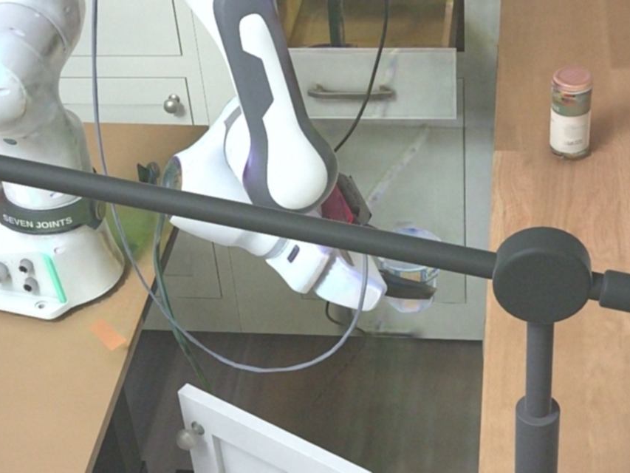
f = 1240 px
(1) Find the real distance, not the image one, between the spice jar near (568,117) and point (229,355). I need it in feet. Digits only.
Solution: 4.5
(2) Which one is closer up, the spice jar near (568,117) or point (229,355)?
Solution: spice jar near (568,117)
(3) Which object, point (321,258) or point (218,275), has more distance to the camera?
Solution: point (218,275)
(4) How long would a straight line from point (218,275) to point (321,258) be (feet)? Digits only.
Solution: 4.1
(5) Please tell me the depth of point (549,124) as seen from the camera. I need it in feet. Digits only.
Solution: 5.2
